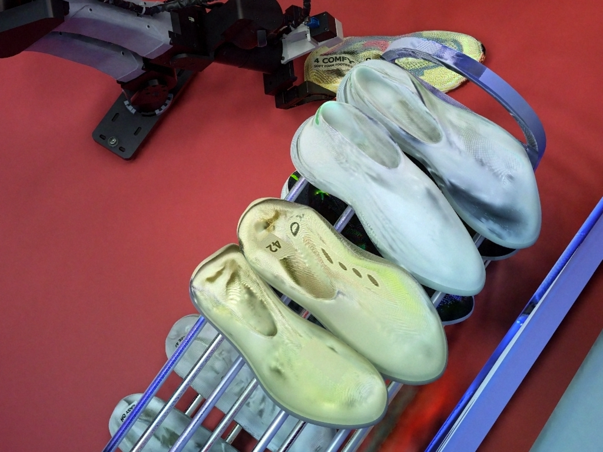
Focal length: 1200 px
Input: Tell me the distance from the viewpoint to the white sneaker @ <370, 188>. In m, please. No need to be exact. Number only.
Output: 1.3
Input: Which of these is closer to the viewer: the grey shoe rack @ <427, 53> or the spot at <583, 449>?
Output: spot at <583, 449>
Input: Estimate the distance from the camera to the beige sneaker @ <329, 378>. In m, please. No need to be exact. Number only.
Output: 1.2
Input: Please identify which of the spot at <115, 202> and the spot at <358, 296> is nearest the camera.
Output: spot at <358, 296>
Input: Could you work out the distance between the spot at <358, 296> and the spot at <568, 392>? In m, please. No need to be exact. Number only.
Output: 0.4
